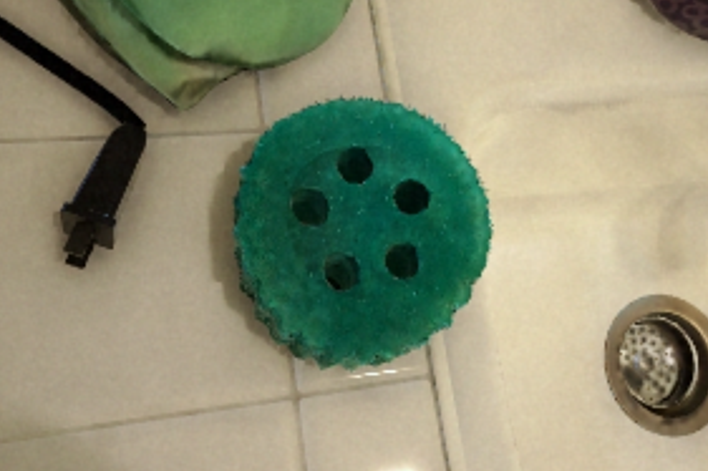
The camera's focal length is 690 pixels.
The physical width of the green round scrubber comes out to 4 in.
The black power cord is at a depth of 10 in.
